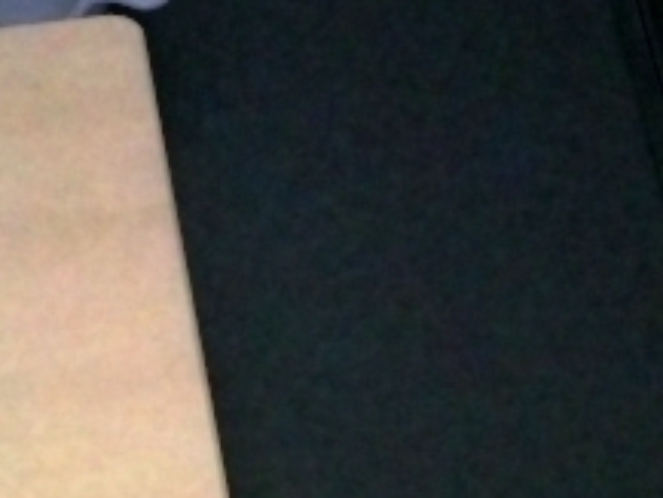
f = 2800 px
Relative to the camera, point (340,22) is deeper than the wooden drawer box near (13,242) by 17 centimetres.
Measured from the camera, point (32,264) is 64 centimetres away.
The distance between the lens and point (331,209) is 78 centimetres.
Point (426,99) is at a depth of 80 centimetres.
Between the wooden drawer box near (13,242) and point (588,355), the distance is 19 centimetres.
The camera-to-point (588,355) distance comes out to 76 centimetres.
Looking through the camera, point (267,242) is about 77 centimetres away.
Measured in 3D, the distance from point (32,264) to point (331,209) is 16 centimetres.
